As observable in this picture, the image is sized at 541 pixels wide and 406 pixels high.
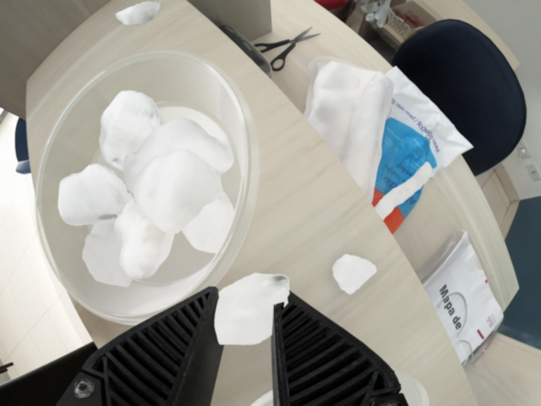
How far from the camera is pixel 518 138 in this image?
30.4 cm

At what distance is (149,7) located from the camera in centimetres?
16.9

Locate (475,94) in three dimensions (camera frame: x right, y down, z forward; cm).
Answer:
(49.4, -26.2, 38.2)

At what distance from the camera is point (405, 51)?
1.643ft

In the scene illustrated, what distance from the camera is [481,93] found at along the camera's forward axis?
0.37m

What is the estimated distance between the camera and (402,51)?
0.51 meters

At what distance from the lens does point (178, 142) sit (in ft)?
0.40

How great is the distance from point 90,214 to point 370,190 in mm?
366

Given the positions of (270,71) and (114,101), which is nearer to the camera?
(114,101)

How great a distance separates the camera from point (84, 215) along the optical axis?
0.385 ft

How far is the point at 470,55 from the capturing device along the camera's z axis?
0.35 m

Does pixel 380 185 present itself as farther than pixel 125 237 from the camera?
Yes

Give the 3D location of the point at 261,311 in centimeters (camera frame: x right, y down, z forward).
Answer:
(-0.2, 3.1, 6.3)

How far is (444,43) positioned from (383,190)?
1.480 ft

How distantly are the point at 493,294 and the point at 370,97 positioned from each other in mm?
486

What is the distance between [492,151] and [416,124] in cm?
22.6

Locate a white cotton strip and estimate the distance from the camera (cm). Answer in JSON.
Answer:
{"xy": [423, 174], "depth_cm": 36.0}

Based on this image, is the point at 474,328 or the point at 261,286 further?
the point at 474,328
